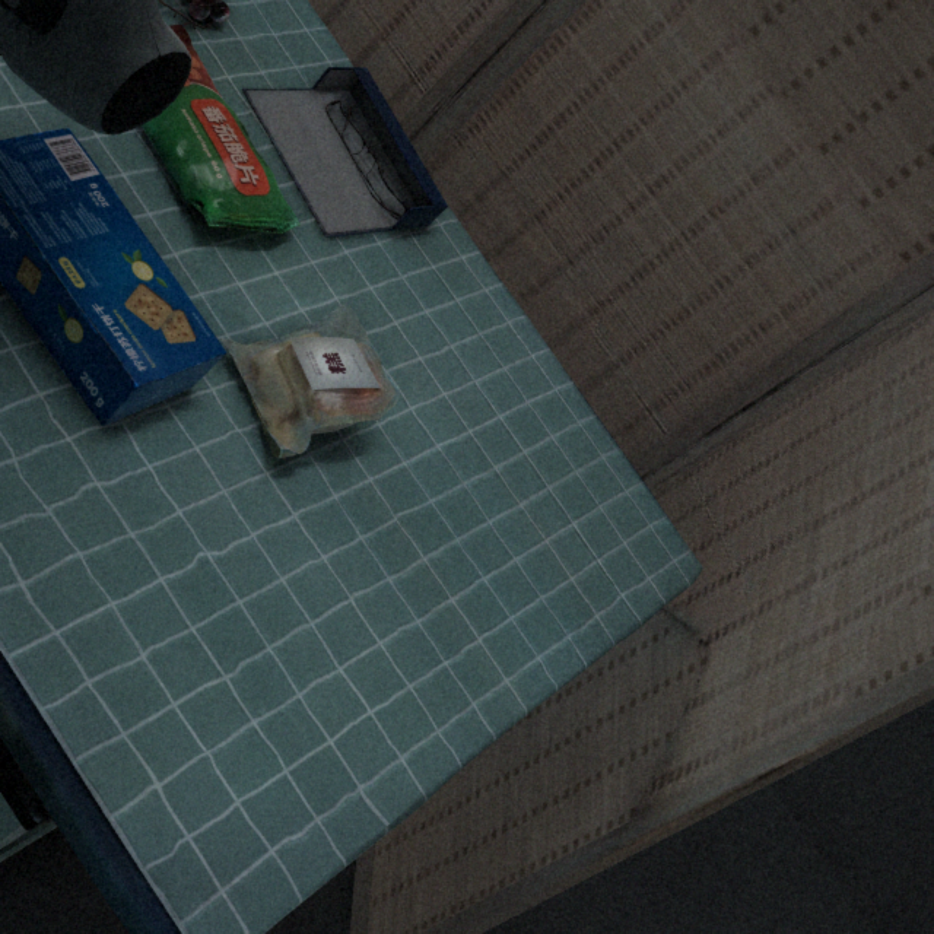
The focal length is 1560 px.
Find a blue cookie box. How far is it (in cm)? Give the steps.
Location: (56, 275)
Endpoints: (23, 315), (142, 231)
Size in pixels = √((142 − 23)² + (315 − 231)²) = 146 px
Physical size ≈ 10.8 cm
Distance from the camera = focal length × physical size ÷ size in pixels = 1560 × 10.8 ÷ 146 = 115.4 cm
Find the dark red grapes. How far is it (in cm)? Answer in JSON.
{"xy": [205, 8], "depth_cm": 138.4}
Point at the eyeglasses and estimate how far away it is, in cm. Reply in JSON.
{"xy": [378, 186], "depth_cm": 142.6}
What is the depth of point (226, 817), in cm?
99.8
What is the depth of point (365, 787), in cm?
108.1
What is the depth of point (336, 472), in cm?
122.1
